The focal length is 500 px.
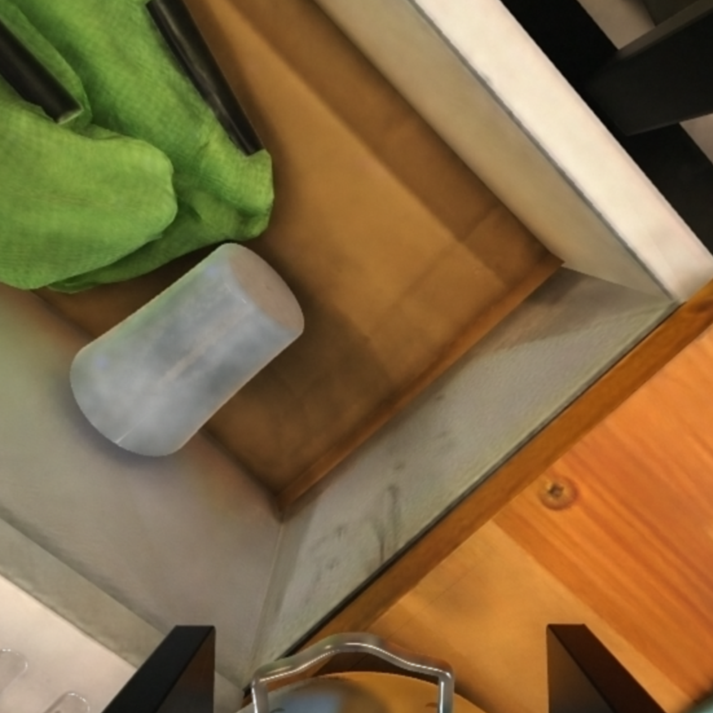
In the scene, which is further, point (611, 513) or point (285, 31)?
point (285, 31)

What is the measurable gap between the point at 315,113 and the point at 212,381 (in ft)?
0.31

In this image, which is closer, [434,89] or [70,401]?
[434,89]

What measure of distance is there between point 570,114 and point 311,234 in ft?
0.33

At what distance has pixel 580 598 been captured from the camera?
0.380 ft

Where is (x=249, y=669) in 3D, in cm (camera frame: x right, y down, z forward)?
(-3.0, 8.8, 14.5)

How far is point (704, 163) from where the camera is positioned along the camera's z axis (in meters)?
0.58

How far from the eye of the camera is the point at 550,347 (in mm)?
138

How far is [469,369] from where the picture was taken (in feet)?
0.56

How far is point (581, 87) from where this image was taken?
0.56 metres

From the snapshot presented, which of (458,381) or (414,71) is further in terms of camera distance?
(458,381)

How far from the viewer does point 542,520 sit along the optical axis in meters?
0.11

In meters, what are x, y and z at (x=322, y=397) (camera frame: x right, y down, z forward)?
(-0.013, 0.016, 0.200)

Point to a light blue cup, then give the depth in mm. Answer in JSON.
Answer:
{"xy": [167, 396], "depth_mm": 160}

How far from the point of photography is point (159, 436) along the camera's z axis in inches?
6.66

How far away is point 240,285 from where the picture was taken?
0.15 m

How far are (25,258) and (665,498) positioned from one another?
180 mm

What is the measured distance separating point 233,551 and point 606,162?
0.16 metres
